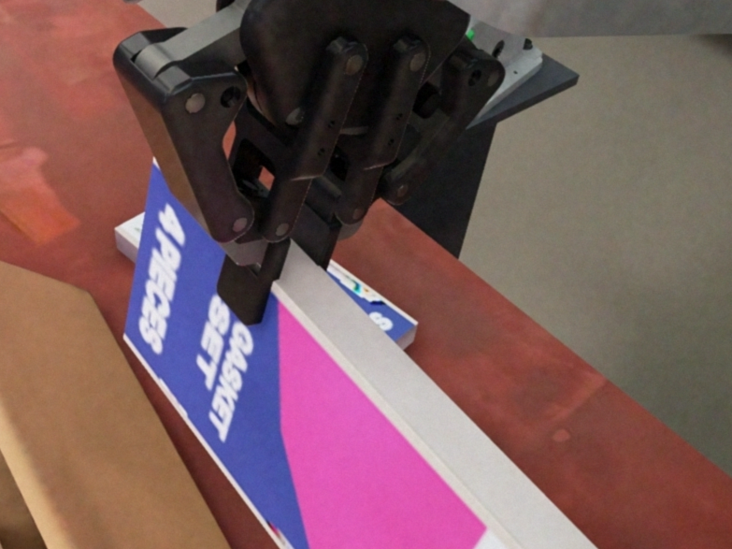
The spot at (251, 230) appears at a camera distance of 25.2 centimeters.
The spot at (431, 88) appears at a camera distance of 28.9 centimeters.
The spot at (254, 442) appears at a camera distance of 30.4 centimeters.
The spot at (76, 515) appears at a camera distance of 36.3 centimeters.
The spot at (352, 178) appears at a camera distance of 26.3 centimeters.
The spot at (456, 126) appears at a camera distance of 28.0 centimeters.
